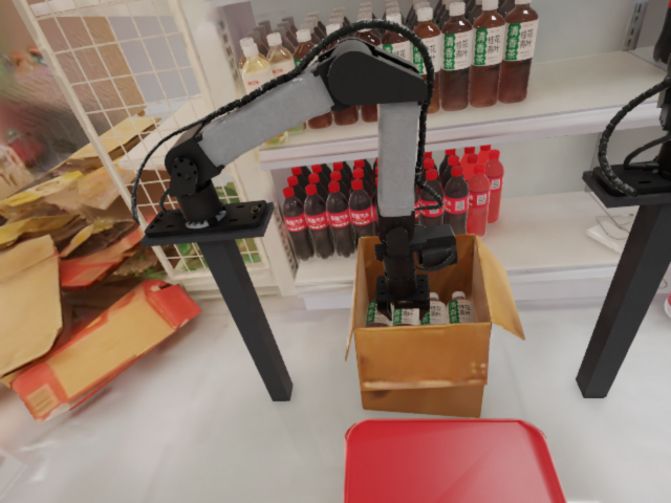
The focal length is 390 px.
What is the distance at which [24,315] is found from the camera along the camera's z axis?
117.1 centimetres

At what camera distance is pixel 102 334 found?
1.112 metres

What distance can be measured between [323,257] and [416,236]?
51.0cm

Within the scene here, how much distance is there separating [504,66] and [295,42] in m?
0.467

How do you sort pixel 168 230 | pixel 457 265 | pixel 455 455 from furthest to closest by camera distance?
1. pixel 457 265
2. pixel 168 230
3. pixel 455 455

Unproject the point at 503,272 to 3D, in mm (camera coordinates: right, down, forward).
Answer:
(354, 45, 822)

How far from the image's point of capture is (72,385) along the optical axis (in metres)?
0.986

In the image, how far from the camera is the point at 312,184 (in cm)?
104.1

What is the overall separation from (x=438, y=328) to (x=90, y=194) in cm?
136.0

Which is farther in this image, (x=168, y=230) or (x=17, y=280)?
(x=17, y=280)

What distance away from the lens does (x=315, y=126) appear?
0.911 m

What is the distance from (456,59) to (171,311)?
0.986m

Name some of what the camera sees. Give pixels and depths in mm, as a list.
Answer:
- small cola bottle (455, 204): 1019 mm
- tea bottle (485, 80): 815 mm

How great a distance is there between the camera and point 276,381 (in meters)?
0.903

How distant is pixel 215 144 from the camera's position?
0.543 meters

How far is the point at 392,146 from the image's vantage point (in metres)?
0.549

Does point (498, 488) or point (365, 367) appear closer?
point (498, 488)

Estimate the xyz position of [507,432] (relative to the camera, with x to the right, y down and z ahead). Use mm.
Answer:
(242, 253, 547)
